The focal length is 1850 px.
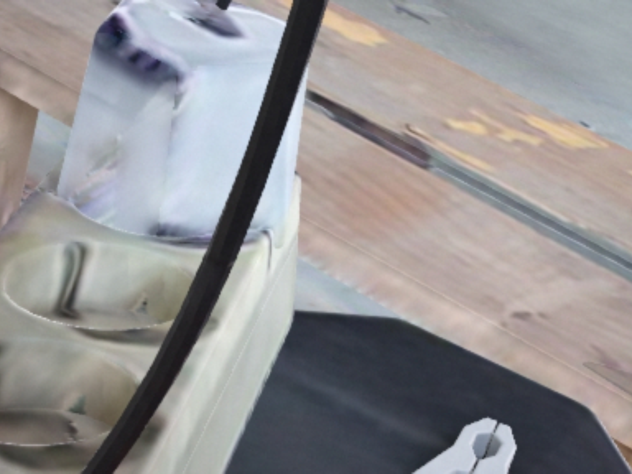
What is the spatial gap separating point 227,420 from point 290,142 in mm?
61

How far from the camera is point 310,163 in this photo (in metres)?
1.112

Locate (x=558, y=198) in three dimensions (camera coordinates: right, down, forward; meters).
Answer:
(0.152, -0.024, 1.158)

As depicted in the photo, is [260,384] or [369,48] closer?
[260,384]

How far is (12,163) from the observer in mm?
1212

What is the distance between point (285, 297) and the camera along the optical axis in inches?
16.91

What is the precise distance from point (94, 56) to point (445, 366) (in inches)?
5.55

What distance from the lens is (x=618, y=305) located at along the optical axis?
41.30 inches

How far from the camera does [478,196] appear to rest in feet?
3.708

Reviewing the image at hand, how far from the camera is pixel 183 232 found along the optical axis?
38.8 centimetres

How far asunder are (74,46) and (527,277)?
334 mm

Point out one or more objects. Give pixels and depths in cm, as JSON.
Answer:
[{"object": "black cable", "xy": [216, 262], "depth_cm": 16.2}]

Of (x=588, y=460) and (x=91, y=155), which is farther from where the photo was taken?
(x=588, y=460)

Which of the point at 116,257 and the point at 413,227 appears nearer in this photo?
the point at 116,257

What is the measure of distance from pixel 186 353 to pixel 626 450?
826 millimetres

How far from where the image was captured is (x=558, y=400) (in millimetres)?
468

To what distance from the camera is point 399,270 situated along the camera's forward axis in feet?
3.347

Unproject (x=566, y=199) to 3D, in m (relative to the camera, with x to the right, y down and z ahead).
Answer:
(0.157, -0.023, 1.159)
